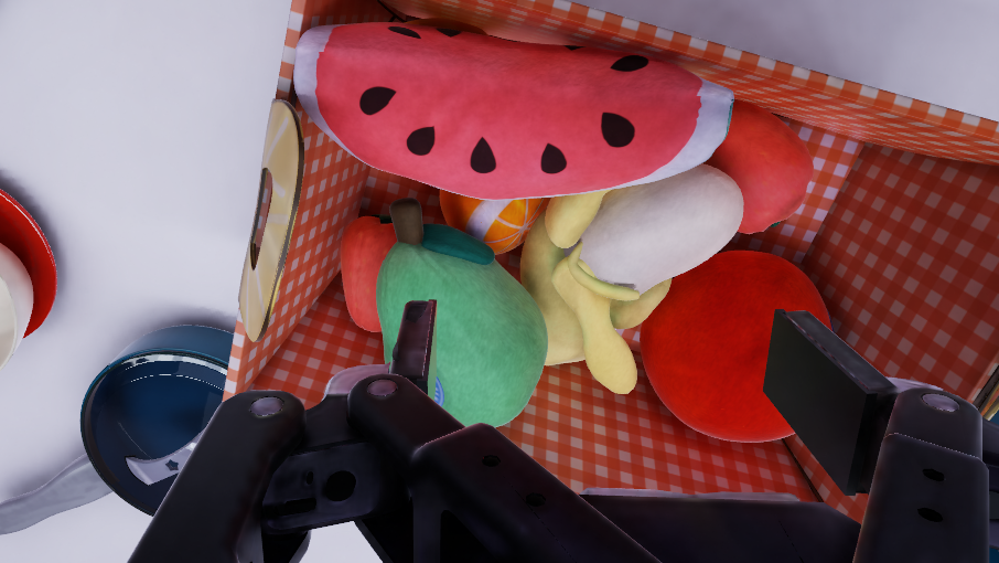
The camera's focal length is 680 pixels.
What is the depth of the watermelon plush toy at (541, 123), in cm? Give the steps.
Physical size ≈ 12.8 cm
Edges: (295, 91), (717, 146)
Size in pixels = √((717 - 295)² + (146 - 91)²) = 426 px
Distance = focal length · physical size / size in pixels = 680 · 12.8 / 426 = 20.4 cm
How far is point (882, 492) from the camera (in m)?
0.08
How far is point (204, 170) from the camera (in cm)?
33.3
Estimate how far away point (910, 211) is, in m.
0.27
